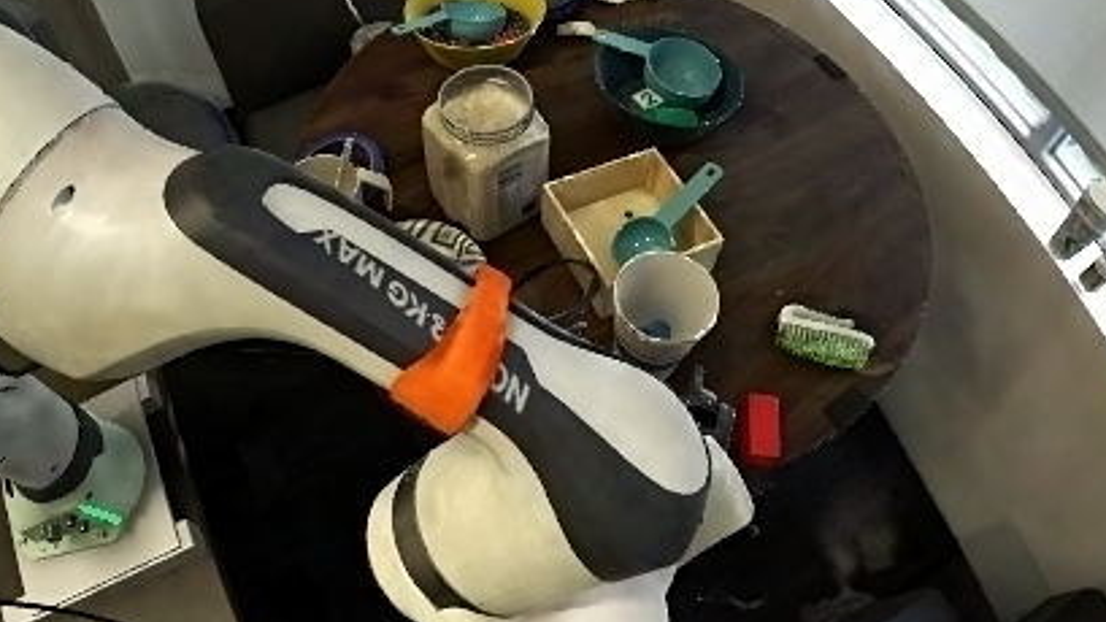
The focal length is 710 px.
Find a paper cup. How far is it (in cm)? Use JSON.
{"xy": [658, 285], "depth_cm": 62.8}
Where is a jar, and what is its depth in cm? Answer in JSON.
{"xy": [507, 150], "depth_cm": 62.1}
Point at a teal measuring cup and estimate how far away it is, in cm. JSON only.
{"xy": [677, 68], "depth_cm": 82.9}
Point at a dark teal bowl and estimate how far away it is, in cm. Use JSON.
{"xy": [612, 74], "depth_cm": 81.0}
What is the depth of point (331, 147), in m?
0.747
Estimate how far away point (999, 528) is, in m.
1.417
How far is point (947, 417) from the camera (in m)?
1.479
